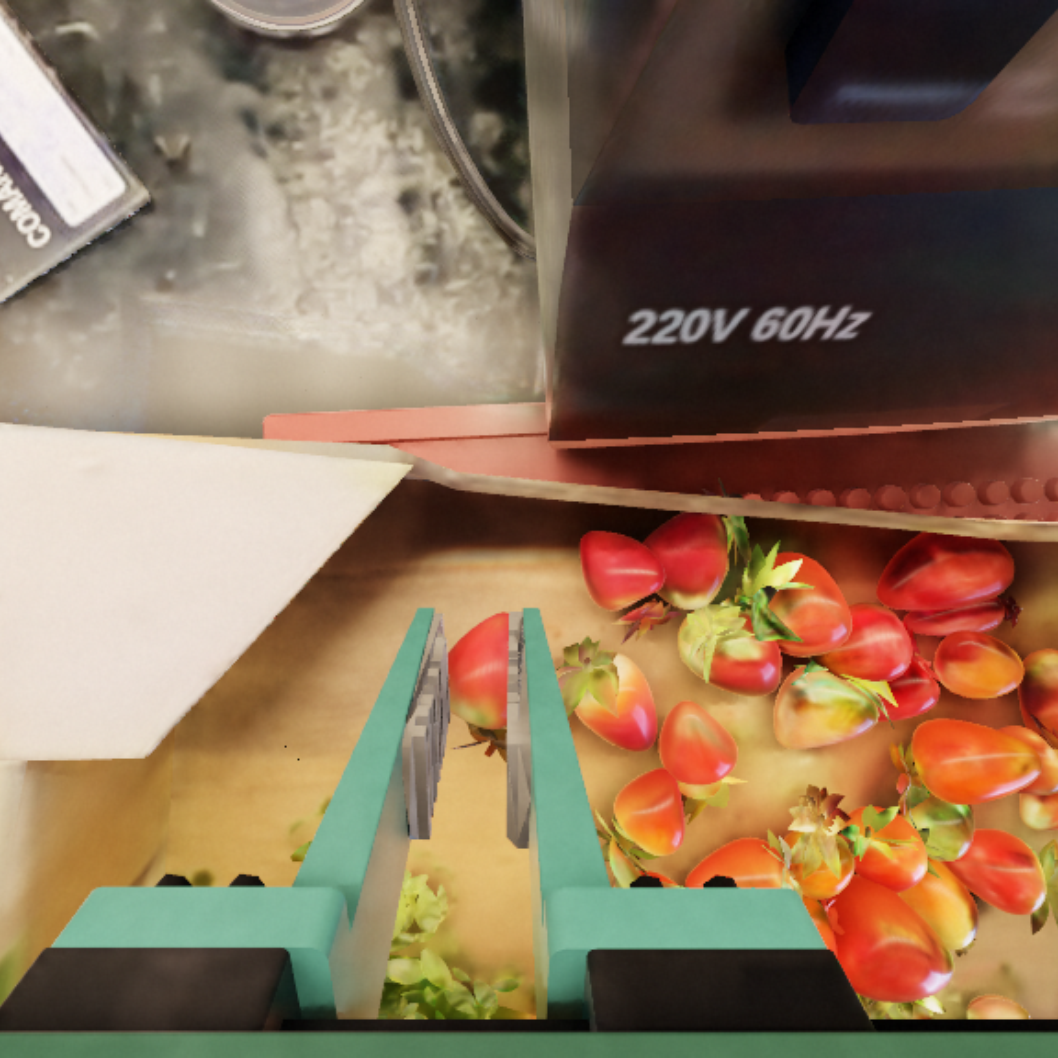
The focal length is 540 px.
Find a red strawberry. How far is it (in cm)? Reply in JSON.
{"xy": [709, 761], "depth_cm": 16.5}
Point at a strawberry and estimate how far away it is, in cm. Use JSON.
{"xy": [990, 864], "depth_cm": 17.3}
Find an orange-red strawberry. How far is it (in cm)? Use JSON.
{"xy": [660, 825], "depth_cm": 16.5}
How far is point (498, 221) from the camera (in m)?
0.19
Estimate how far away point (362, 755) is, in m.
0.08
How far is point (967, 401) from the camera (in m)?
0.15
